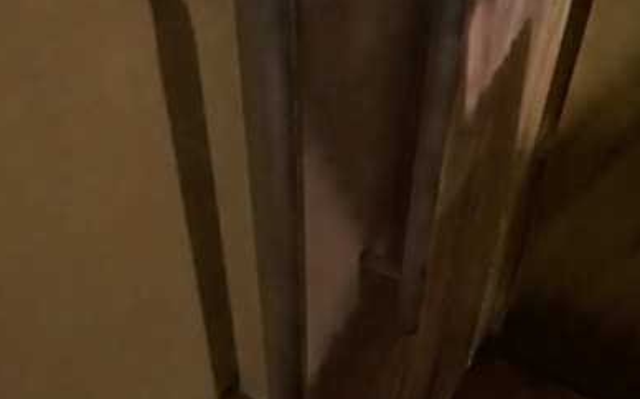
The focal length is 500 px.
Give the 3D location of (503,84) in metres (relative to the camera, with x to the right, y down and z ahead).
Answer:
(0.152, -0.093, 0.408)

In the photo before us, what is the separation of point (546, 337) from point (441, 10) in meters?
0.683

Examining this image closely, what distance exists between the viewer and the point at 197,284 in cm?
16.0

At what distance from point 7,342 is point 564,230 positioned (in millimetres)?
659

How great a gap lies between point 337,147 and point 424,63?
83 millimetres

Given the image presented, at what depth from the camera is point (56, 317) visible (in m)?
0.120

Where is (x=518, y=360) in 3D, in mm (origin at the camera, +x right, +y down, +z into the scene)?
(356, 288, 880)

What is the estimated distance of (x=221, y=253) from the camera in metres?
0.165

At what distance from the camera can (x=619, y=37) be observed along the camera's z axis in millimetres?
518

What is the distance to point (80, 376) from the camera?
13.2 cm

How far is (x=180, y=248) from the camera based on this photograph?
0.487 ft

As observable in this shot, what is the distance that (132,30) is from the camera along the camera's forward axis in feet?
0.374

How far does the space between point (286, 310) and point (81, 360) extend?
54 mm

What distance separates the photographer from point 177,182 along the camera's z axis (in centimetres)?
13.9

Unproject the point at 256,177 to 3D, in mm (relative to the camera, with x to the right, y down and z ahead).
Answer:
(-15, -5, 118)

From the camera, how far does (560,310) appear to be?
2.298 ft

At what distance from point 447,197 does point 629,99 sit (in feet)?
1.025
